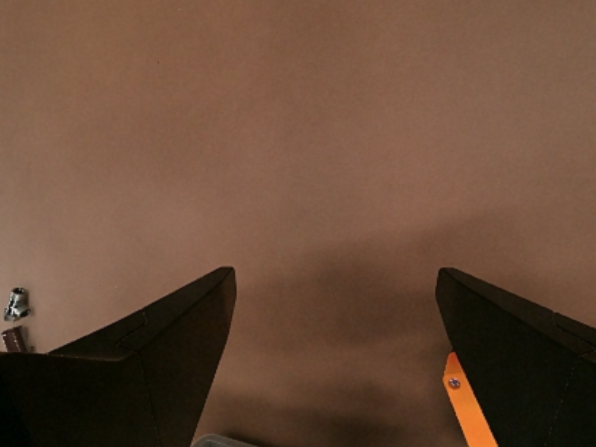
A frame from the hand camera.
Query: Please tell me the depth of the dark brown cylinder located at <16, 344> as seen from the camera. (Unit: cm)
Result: Around 61.4 centimetres.
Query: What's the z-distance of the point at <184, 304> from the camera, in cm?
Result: Around 7.8 centimetres.
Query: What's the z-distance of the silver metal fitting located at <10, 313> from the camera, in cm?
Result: Around 60.4 centimetres.
